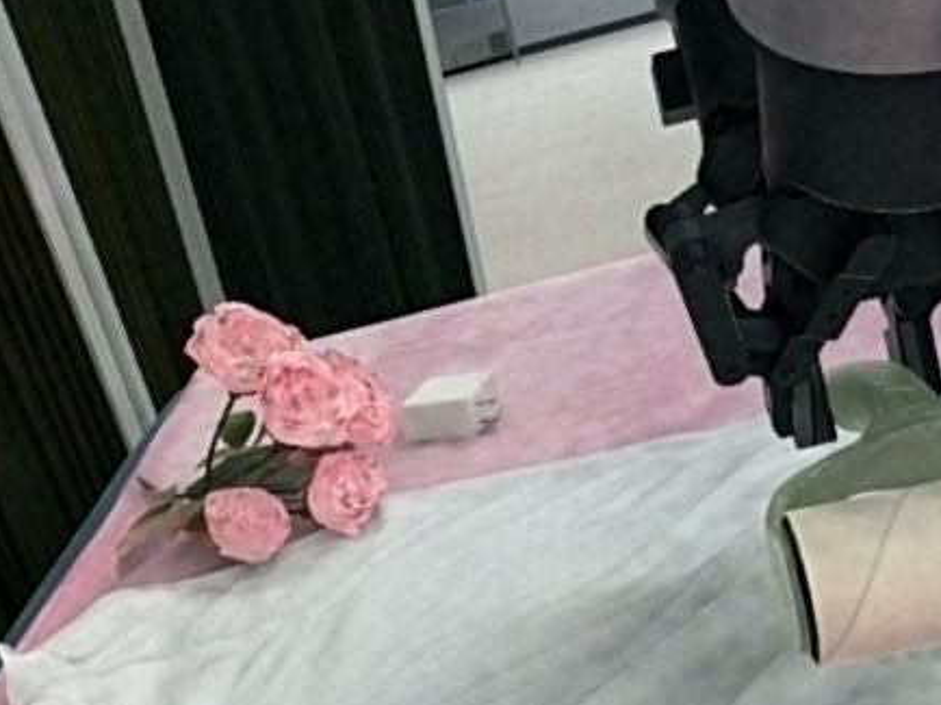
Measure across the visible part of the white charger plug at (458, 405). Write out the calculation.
True size: about 6.8 cm
Opposite edges: (401, 412), (500, 400)
Size in the image = sqrt((500 - 401)^2 + (412 - 400)^2) = 100 px
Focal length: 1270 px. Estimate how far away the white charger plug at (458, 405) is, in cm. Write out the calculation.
Distance from the camera = focal length * true size / size in the image = 1270 * 6.8 / 100 = 86.4 cm
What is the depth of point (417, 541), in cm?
68.5
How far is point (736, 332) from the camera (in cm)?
38.4
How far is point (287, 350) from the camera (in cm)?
71.5
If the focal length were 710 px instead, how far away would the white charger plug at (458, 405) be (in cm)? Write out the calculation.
Distance from the camera = focal length * true size / size in the image = 710 * 6.8 / 100 = 48.3 cm
